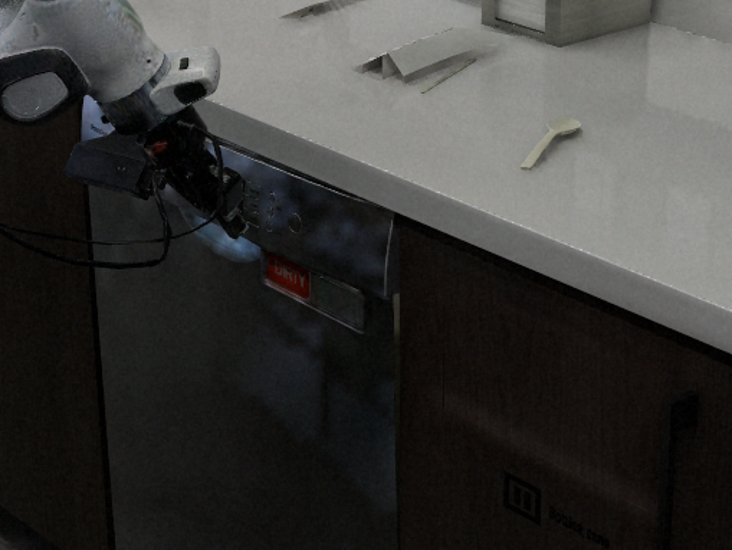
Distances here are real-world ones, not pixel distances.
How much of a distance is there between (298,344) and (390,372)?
158mm

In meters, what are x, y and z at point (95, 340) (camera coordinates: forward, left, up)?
(2.795, 0.349, -0.085)

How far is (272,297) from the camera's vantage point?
2.422 m

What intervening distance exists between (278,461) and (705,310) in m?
0.758

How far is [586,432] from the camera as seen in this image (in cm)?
206.9

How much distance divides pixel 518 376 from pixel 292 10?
793 mm

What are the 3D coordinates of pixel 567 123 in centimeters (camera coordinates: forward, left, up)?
(231.2, -21.4, 16.1)

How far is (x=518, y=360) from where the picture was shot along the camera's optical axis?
2.122 meters

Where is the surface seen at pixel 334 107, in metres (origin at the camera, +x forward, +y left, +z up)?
(2.388, 0.035, 0.184)

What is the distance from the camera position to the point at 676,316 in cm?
191.7

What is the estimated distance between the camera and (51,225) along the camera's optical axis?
9.198 feet

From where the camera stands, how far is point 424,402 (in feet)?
7.419

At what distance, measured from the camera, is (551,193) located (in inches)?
83.91

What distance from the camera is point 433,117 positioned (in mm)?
2352

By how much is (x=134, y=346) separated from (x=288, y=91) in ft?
1.453

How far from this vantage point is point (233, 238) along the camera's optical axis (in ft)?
7.752
